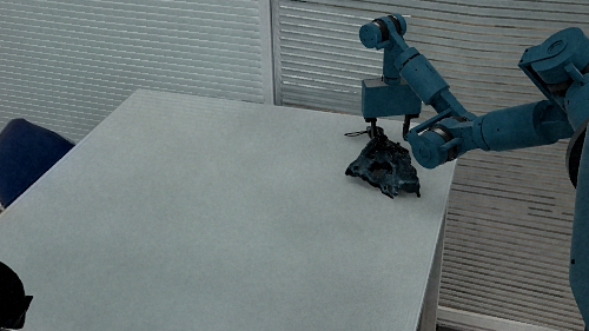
[INFO] sensor-to-point at (404, 110) distance: 5.8 feet
[INFO] the point at (134, 233)/the point at (505, 119) closer to camera: the point at (505, 119)
[INFO] deeper of the point at (284, 154) and the point at (487, 134): the point at (284, 154)
